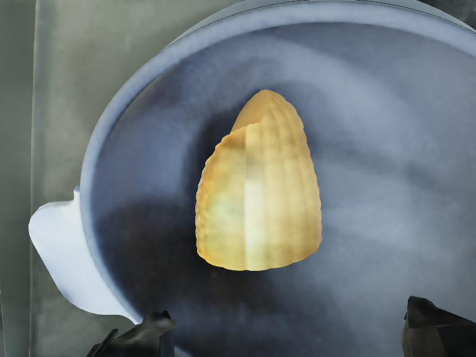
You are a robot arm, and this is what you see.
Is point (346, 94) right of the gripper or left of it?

Right.

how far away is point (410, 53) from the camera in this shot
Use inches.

4.9 inches.

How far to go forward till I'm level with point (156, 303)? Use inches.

1.4 inches.

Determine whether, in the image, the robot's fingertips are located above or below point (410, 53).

Below.

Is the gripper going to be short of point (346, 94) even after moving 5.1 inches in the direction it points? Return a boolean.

False

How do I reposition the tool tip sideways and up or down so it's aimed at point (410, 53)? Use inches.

Right by 1.4 inches; up by 1.9 inches.

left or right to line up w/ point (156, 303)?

Left.

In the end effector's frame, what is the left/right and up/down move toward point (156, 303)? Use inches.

Left by 1.4 inches; down by 1.0 inches.

